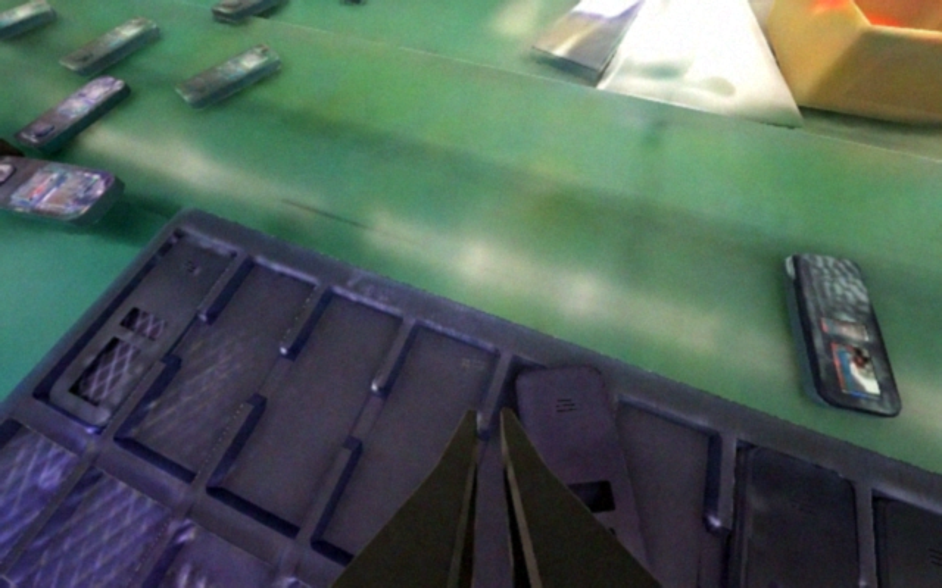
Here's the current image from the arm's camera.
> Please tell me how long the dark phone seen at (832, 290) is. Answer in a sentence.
The estimated length of the dark phone seen at (832, 290) is 11.5 centimetres.
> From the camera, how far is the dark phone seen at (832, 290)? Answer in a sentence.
The dark phone seen at (832, 290) lies at roughly 23.3 centimetres from the camera.
